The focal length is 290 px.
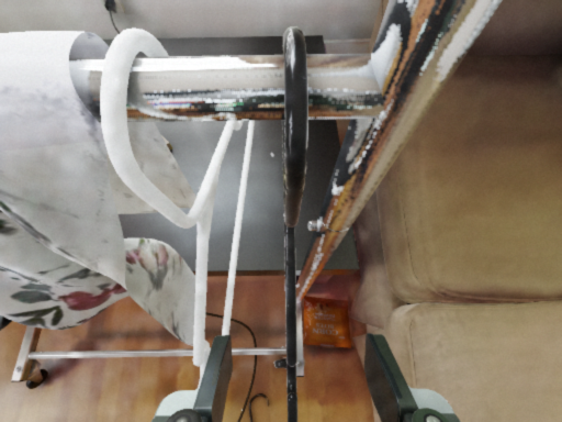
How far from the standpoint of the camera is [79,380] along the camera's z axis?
82.2 centimetres

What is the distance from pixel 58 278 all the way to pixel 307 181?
0.404 metres

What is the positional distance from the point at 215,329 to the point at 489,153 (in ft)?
2.695

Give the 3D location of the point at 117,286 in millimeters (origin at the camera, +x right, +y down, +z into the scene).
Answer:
(-169, 78, 301)

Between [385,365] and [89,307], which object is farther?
[89,307]

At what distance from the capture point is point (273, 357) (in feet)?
2.761

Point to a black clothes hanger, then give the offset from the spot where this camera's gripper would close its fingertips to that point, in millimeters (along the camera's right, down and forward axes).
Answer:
(295,174), offset (-3, -76, -49)

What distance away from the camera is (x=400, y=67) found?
8.0 cm

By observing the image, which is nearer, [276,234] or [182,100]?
[182,100]

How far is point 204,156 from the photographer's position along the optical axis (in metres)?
0.569

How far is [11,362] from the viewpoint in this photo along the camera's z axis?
841 millimetres

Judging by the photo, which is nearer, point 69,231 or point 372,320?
point 69,231

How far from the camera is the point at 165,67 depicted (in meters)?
0.089

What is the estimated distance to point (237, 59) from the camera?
9.1 centimetres

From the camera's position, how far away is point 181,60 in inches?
3.57

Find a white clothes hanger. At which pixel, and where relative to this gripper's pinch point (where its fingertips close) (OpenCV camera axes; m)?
[111,96], offset (-0.056, -0.097, -0.058)

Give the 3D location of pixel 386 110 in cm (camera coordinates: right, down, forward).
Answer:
(3.4, -3.3, 9.4)

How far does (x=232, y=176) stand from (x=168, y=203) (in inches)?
17.30

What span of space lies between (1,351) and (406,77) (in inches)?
48.68
